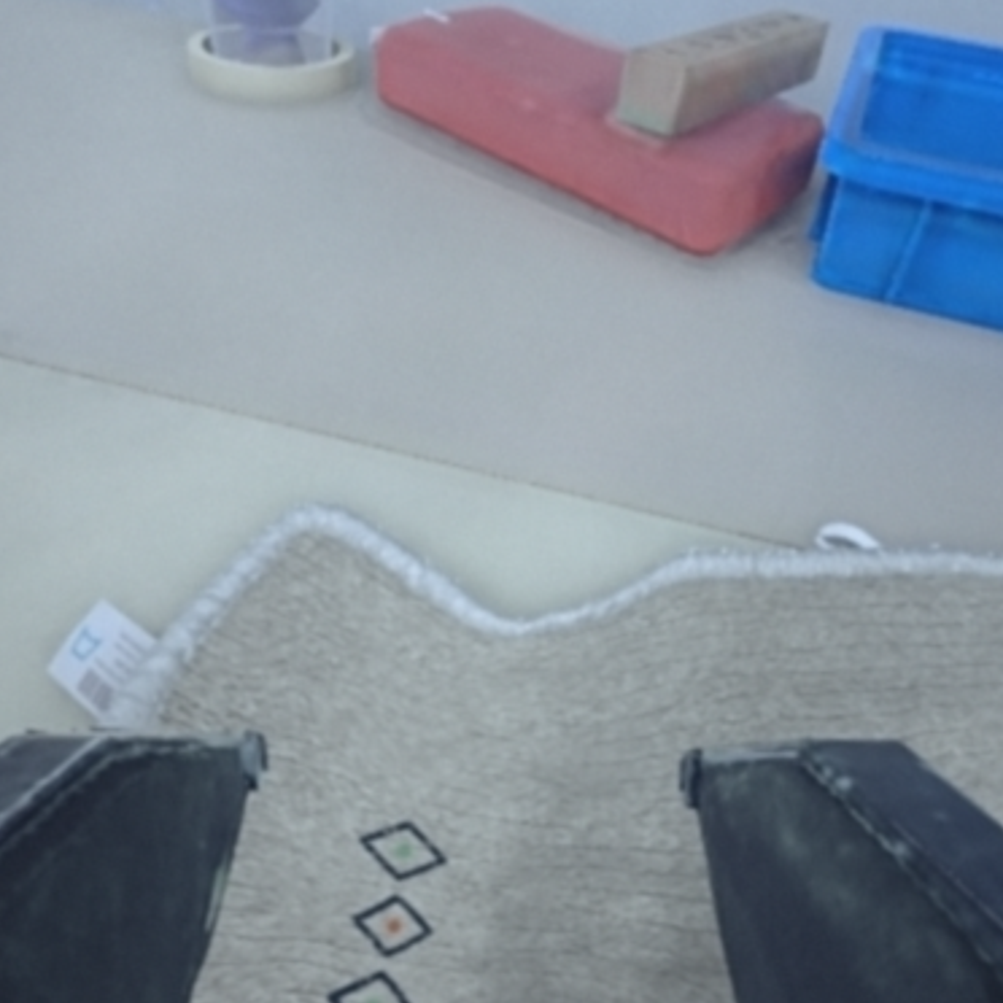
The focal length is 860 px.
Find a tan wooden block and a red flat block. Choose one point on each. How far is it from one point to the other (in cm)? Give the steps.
Tan wooden block: pixel (775, 52), depth: about 42.6 cm
Red flat block: pixel (470, 82), depth: about 44.8 cm
Gap in the image plane: about 15.1 cm
Depth gap = 44.8 - 42.6 = 2.2 cm
Straight-line distance = sqrt(gap in the image plane^2 + depth gap^2) = sqrt(15.1^2 + 2.2^2) = 15.3 cm
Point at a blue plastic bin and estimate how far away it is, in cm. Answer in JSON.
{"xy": [977, 181], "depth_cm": 33.1}
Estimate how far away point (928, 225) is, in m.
0.356
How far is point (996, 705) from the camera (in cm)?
20.6
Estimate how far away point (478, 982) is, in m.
0.159
